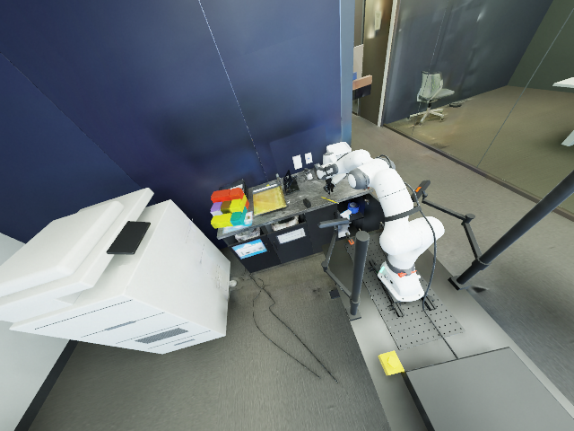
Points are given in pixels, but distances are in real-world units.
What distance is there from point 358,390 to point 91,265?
1901 millimetres

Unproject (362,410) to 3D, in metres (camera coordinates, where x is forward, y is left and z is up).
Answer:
(1.207, -0.535, -1.376)

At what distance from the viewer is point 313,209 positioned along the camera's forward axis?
4.974 feet

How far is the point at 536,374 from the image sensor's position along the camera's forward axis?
64.6 centimetres

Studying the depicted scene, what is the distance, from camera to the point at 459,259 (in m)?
1.722

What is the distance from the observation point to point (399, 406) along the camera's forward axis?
0.671 meters

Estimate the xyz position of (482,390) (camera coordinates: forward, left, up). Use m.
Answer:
(0.595, -0.681, -0.606)

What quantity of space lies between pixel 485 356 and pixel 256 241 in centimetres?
149.7

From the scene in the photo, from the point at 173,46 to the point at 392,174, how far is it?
157.5cm

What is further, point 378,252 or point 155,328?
point 155,328

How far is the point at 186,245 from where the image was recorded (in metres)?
1.543

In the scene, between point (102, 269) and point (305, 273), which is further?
point (305, 273)

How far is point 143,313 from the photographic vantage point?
1.094 m

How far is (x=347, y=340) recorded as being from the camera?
1.491 meters

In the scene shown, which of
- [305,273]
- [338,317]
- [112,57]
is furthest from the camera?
[305,273]

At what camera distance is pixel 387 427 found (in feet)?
3.723

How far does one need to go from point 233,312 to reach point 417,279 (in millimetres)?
1782
